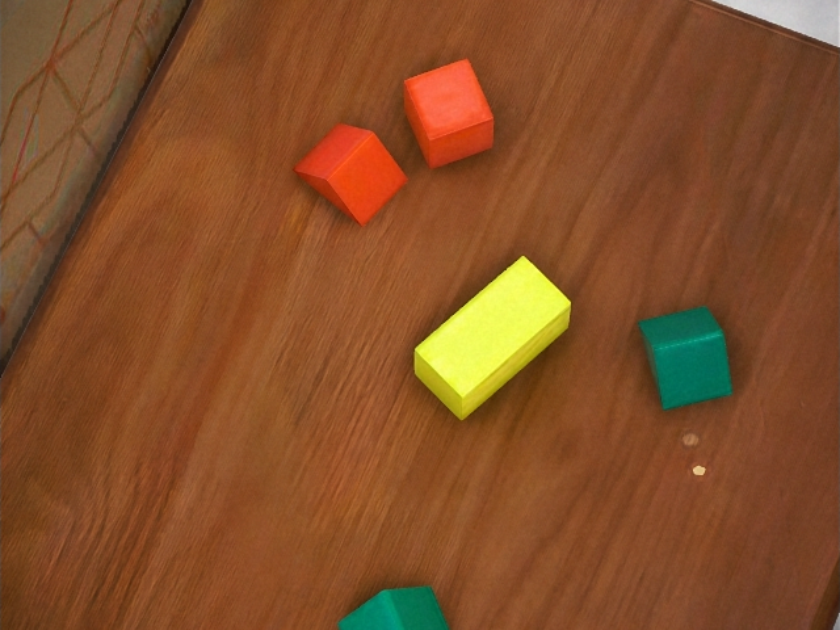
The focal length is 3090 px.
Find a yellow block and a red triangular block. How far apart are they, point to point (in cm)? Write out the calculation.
Yellow block: at (477, 372), depth ≈ 122.4 cm
Red triangular block: at (360, 160), depth ≈ 127.1 cm
Difference across the image ≈ 9.8 cm
Depth difference = 127.1 − 122.4 = 4.7 cm
Total distance = √(difference across the image² + depth difference²) = √(9.8² + 4.7²) = 10.9 cm
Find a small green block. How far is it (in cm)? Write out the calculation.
Position in the image: (689, 370)
Edges: (677, 312), (698, 402)
Apparent span = √((698 − 677)² + (402 − 312)²) = 92 px
Actual span ≈ 3.9 cm
Distance = focal length × actual span / apparent span = 3090 × 3.9 / 92 = 131.0 cm
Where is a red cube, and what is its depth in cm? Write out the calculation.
Position in the image: (454, 101)
Edges: (431, 71), (466, 157)
Apparent span = √((466 − 431)² + (157 − 71)²) = 93 px
Actual span ≈ 4.0 cm
Distance = focal length × actual span / apparent span = 3090 × 4.0 / 93 = 132.9 cm
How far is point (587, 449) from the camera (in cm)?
124.3
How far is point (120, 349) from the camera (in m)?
1.260
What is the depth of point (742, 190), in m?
1.285
